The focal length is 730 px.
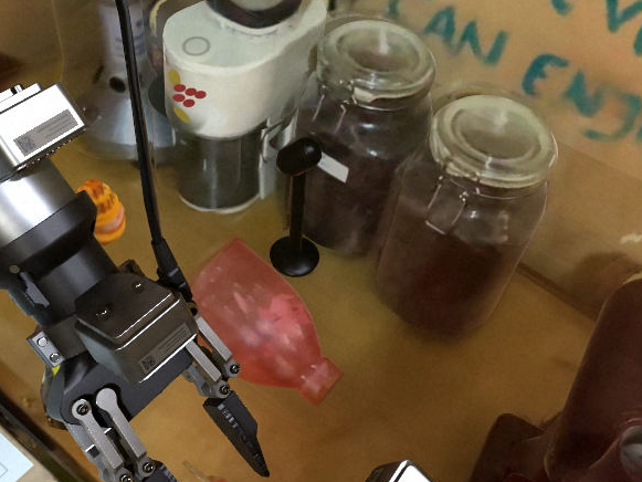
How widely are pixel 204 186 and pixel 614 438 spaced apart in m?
0.460

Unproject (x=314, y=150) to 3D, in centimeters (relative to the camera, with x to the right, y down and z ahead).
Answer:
(-0.6, -7.8, 62.6)

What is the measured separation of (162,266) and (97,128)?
1.508 feet

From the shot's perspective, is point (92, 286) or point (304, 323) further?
point (304, 323)

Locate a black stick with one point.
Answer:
(293,163)

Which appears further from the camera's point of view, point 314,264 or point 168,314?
point 314,264

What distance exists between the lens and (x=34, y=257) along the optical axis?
1.105ft

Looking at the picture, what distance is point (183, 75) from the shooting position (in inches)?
23.48

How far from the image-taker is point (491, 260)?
60.6 centimetres

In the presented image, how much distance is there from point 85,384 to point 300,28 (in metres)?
0.395

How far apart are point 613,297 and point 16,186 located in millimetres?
403

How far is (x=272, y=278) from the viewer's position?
0.610 metres

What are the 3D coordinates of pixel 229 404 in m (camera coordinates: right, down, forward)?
(-0.053, 0.093, 0.414)

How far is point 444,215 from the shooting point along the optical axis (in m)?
0.583

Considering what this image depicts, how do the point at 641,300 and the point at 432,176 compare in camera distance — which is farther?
the point at 432,176

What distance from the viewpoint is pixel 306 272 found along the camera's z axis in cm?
72.4

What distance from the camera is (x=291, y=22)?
2.122 feet

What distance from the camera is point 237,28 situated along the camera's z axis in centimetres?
62.7
